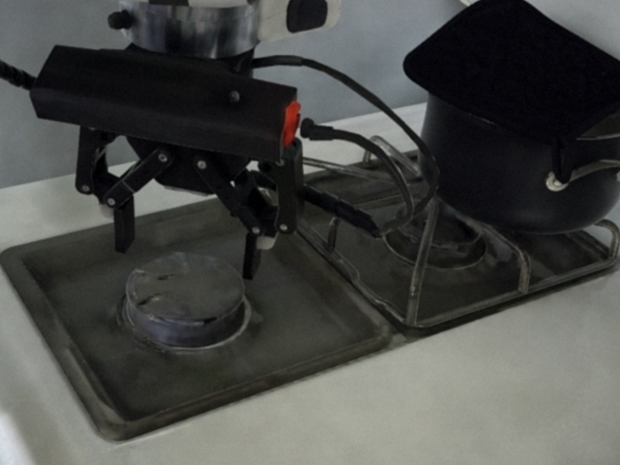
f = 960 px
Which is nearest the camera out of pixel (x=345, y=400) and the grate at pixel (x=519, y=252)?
pixel (x=345, y=400)
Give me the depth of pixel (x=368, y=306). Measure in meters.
around 0.693 metres
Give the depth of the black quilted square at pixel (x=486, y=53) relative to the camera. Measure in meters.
around 0.747 metres
